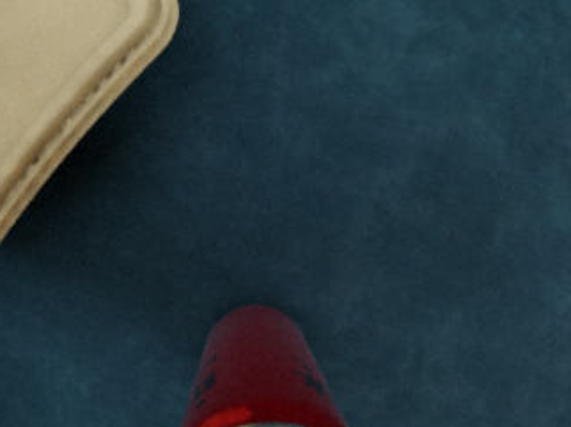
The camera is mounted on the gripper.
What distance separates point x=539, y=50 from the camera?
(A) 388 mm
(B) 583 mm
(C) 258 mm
C
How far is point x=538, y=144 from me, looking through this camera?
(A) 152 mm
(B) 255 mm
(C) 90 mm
B
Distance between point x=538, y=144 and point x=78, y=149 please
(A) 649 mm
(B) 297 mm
B
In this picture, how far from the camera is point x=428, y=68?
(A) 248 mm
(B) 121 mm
A
